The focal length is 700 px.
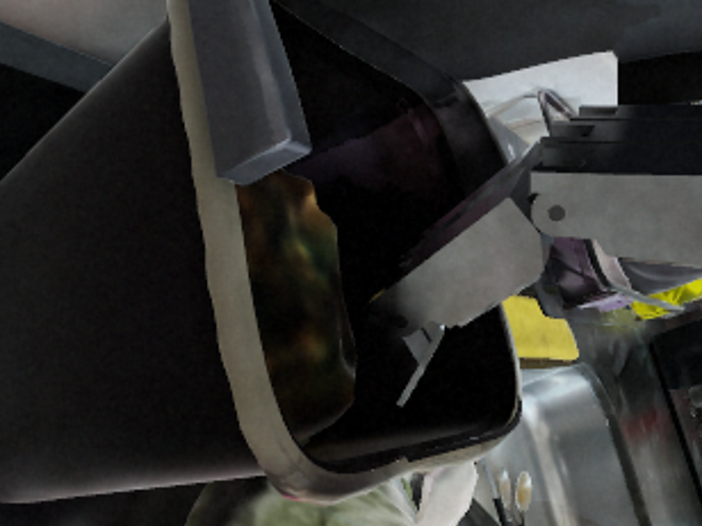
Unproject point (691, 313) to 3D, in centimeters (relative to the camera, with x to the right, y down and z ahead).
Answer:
(85.8, 12.4, 169.9)

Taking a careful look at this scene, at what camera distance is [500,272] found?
8.15 inches

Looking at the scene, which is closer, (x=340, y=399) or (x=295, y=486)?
(x=295, y=486)

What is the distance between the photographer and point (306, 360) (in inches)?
12.31

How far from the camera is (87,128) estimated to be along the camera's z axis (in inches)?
10.56

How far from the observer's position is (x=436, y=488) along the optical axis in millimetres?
371

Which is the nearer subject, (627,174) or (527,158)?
(627,174)

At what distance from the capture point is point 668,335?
1.37m

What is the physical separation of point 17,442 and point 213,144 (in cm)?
15.8

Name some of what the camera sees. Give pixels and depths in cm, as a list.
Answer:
- black dish rack (700,349): 133.2 cm

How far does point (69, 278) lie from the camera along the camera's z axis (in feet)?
0.88

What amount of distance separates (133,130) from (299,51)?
3.49 inches

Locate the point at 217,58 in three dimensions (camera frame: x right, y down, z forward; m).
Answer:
(-0.038, -0.061, 0.209)

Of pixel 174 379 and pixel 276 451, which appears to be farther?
pixel 174 379

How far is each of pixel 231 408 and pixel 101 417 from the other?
63mm

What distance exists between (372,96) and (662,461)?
3.808 ft

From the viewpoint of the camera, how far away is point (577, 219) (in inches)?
7.53

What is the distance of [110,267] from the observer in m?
0.25
